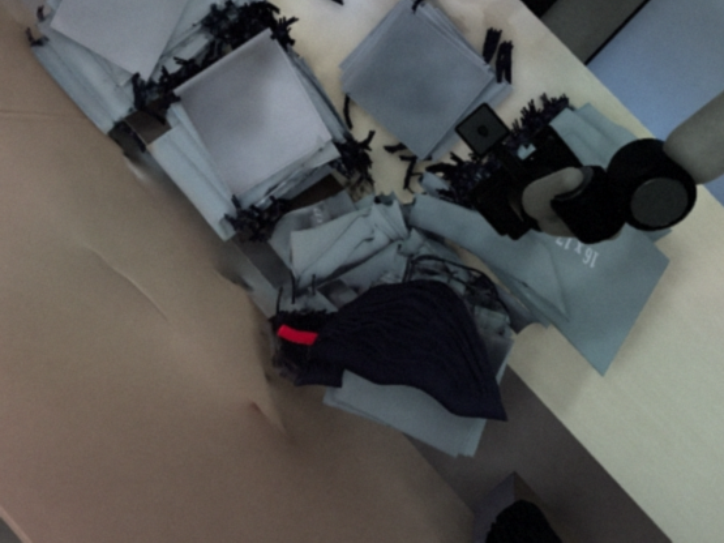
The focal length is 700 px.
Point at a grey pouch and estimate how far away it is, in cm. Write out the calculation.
Pixel: (252, 144)
Endpoints: (224, 57), (289, 164)
Size in the image = sqrt((289 - 224)^2 + (164 - 57)^2) = 125 px
Physical size ≈ 16.9 cm
Depth = focal length * physical size / size in the image = 700 * 16.9 / 125 = 94.6 cm
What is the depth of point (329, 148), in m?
0.930
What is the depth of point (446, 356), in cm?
77.7
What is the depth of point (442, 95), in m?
1.033
